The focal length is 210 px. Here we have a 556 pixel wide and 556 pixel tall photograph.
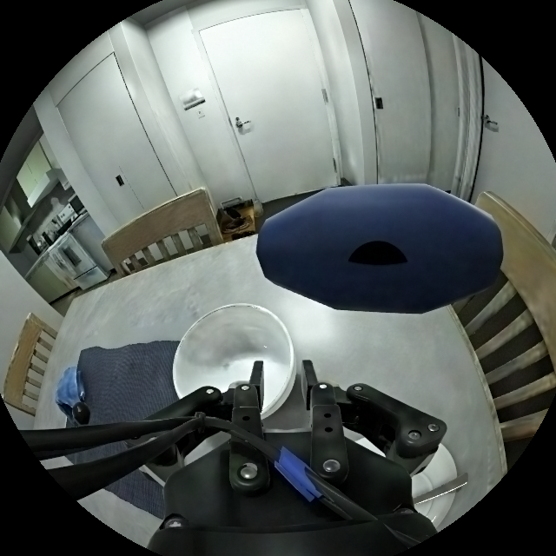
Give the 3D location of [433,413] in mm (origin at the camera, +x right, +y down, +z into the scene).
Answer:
(196, 171, 170)

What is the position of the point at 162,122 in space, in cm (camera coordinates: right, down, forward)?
(-90.9, -123.1, 113.1)

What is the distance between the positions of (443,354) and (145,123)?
1.968m

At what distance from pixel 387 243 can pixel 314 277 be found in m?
0.016

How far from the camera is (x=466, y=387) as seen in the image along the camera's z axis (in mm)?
170

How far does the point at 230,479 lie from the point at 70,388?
21.84 inches

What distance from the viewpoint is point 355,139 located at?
1.413m

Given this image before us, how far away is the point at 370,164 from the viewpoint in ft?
4.839

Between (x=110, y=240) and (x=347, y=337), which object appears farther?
(x=110, y=240)

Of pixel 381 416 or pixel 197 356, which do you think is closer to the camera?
pixel 381 416

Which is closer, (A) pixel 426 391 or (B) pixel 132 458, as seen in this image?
(B) pixel 132 458

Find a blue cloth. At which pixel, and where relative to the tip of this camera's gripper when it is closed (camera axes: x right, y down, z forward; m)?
(69, 380), offset (-0.505, 0.175, 0.127)

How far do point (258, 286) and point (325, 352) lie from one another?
0.177 metres

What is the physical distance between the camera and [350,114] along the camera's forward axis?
1.279m

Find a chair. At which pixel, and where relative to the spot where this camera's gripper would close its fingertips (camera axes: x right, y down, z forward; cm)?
(54, 335), offset (-98.5, 18.2, 35.3)

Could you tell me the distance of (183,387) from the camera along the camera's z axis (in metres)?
0.211

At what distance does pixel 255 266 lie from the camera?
42.4cm

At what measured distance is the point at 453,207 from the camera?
1.3cm

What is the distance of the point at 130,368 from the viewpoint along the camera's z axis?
1.036 ft
